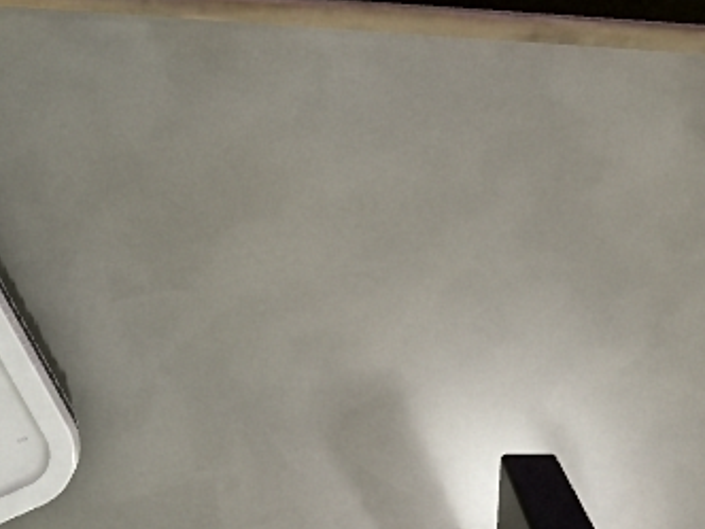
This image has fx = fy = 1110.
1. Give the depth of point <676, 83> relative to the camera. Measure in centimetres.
44.6 centimetres
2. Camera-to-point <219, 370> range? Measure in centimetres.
46.4 centimetres
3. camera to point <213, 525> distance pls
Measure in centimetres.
47.9 centimetres
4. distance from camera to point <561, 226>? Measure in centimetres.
45.7 centimetres
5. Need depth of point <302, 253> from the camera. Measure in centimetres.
45.5 centimetres
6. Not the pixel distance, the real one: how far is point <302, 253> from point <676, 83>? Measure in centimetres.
16.2 centimetres
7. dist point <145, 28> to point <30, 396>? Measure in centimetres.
15.0 centimetres
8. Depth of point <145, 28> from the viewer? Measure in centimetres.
43.2 centimetres
